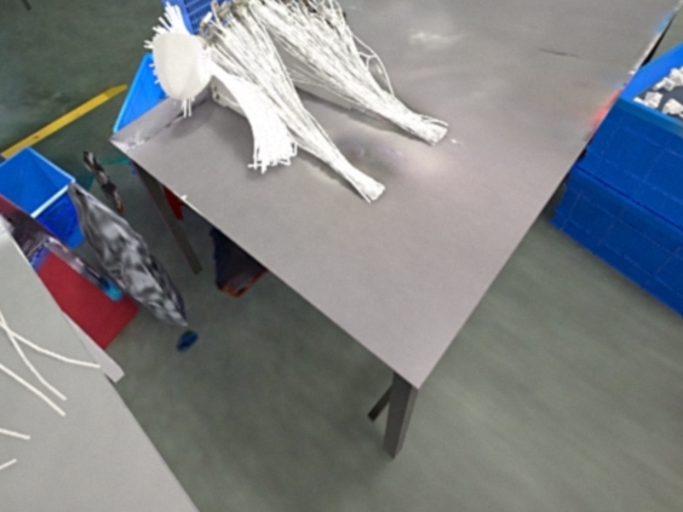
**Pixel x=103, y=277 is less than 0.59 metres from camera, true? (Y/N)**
N

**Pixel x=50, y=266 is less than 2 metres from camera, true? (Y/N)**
Y

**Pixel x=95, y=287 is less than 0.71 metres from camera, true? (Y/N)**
N

